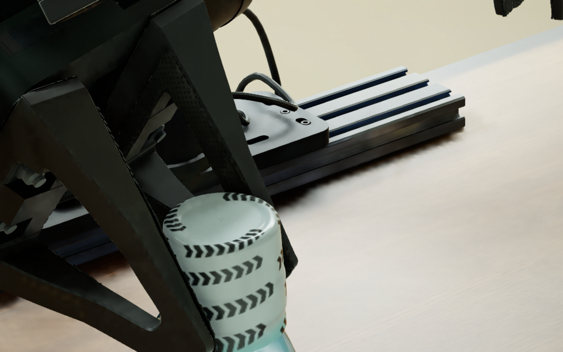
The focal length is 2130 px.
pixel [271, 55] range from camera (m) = 1.247
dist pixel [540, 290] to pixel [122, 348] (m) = 0.219
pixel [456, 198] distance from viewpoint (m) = 1.201
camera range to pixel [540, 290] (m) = 1.104
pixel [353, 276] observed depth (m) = 1.124
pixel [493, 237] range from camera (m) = 1.158
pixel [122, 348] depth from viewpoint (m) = 1.066
